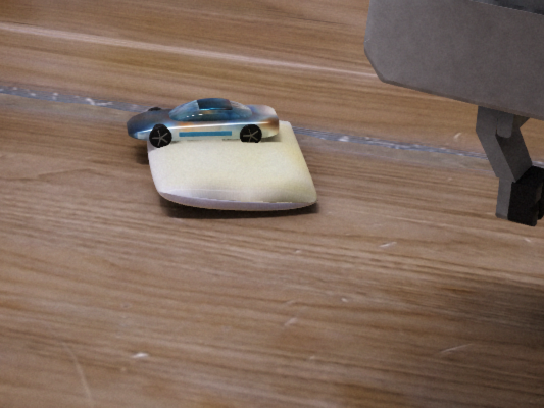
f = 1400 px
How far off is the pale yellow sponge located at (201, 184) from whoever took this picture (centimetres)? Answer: 65.6 centimetres
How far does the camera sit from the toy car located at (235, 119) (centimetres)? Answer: 70.5 centimetres
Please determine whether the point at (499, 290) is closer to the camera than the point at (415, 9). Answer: No
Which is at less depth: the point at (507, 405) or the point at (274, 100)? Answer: The point at (507, 405)
